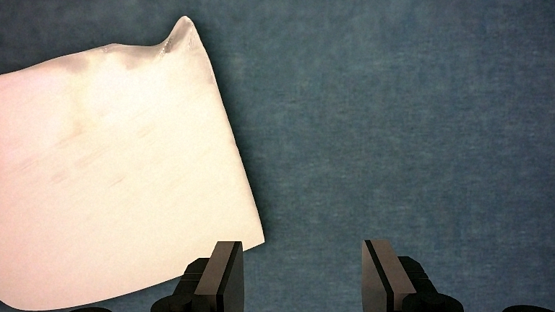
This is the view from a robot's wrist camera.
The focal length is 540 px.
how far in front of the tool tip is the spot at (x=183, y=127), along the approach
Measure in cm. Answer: Roughly 30.8 centimetres.
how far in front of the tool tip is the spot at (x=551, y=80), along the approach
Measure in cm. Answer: Roughly 34.4 centimetres.
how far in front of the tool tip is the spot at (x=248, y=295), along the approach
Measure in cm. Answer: Roughly 33.9 centimetres.
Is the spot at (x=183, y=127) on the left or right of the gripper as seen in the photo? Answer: Left.
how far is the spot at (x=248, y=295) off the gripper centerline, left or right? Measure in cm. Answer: Left: 4.5 centimetres.
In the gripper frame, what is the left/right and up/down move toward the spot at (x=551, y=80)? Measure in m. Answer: Right: 0.224 metres / up: 0.035 metres.
